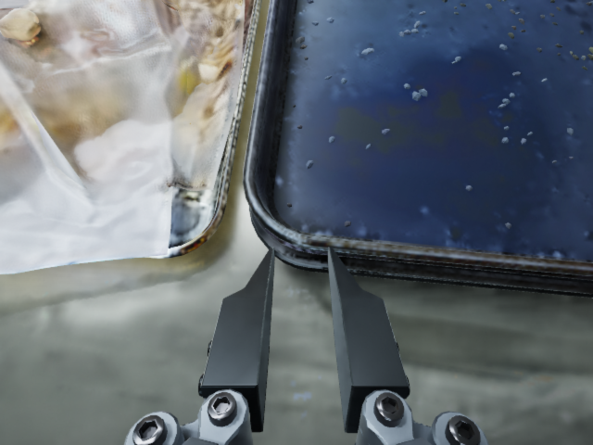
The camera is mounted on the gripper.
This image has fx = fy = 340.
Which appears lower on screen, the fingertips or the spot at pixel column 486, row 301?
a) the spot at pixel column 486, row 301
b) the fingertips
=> a
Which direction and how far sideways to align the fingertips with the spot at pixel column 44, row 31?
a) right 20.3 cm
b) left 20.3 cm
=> b
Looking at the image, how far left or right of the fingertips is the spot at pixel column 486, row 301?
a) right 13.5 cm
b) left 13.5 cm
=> a
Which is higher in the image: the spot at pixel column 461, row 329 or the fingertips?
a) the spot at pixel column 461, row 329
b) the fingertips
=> b
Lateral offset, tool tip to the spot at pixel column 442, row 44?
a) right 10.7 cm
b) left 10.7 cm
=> a
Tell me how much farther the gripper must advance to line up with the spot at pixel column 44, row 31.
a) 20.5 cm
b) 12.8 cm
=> a
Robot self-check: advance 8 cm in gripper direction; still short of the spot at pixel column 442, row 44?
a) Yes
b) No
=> a
